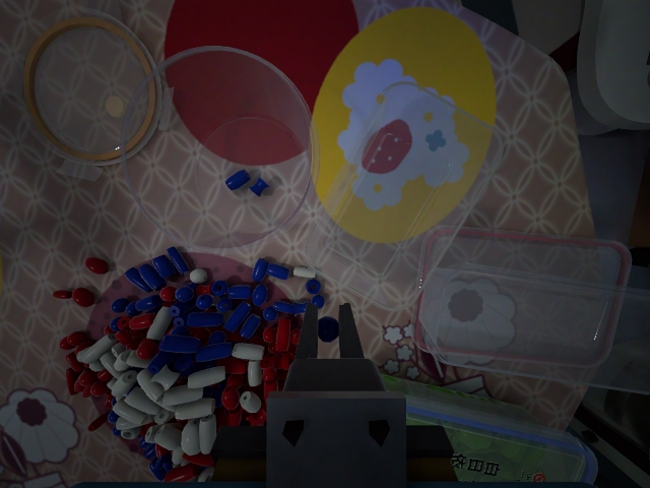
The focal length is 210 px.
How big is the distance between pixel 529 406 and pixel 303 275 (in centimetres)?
31.3

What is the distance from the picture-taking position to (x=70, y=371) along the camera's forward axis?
0.252 meters

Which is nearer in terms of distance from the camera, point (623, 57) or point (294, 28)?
point (294, 28)

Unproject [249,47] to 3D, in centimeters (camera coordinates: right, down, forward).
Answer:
(-7.9, -20.6, 22.1)

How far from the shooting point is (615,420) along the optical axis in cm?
49.6

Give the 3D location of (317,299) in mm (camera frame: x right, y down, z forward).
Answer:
(-8, 61, 233)

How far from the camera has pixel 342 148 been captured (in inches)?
8.98

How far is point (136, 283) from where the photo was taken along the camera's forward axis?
0.764 feet

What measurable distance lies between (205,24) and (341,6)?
0.466 feet

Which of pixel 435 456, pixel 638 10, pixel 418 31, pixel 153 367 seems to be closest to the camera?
pixel 435 456

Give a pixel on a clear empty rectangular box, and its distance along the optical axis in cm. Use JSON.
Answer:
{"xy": [529, 308], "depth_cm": 22.3}

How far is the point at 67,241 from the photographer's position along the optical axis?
0.246 m

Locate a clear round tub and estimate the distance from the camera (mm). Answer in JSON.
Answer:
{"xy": [209, 96], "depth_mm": 194}

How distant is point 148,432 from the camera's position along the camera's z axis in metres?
0.215

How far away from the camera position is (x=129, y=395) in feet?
0.656

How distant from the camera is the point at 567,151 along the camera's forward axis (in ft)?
0.731

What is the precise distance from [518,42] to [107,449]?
672 millimetres

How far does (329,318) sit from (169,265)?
20.1 cm

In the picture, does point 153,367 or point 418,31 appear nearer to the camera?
point 153,367
